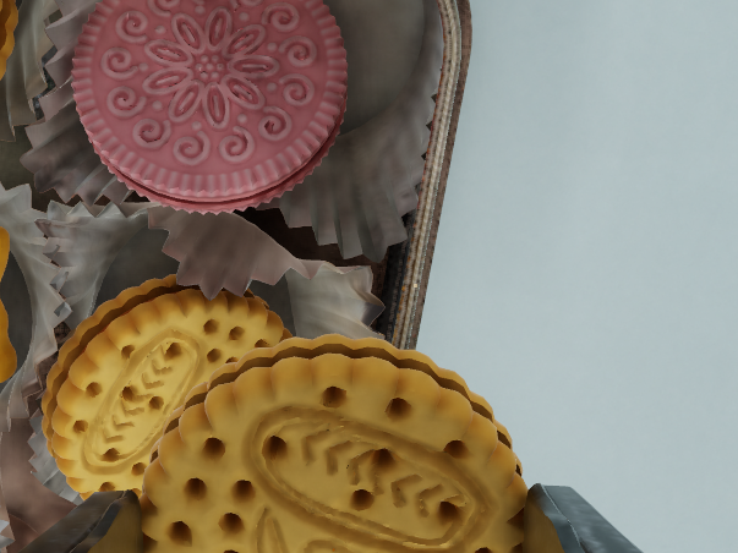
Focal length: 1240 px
In this image, the pink cookie @ (227, 64) sits on the gripper's left.
Along the tool axis, the pink cookie @ (227, 64) sits beyond the tool tip by 8 centimetres.
